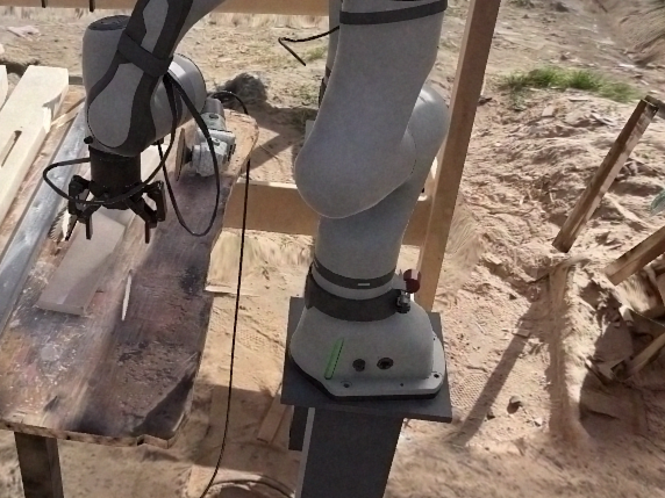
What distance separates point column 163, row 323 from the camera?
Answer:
Seen from the camera, point column 163, row 323 lies at a depth of 1.263 meters.
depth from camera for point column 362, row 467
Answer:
Measured from the camera, point column 362, row 467 is 1.316 meters away.
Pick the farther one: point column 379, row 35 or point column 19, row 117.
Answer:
Out of point column 379, row 35 and point column 19, row 117, the one further from the camera is point column 19, row 117.
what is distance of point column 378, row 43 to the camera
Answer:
In this image, the depth of point column 378, row 43 is roughly 0.927 meters.
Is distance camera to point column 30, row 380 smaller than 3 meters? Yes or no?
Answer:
Yes.
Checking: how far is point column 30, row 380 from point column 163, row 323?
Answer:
The actual distance between point column 30, row 380 and point column 163, row 323 is close to 0.218 meters.
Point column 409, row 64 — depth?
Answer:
Looking through the camera, point column 409, row 64 is about 0.942 meters away.
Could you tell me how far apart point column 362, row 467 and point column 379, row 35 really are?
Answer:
Straight-line distance, point column 362, row 467 to point column 379, row 35: 0.686 meters.
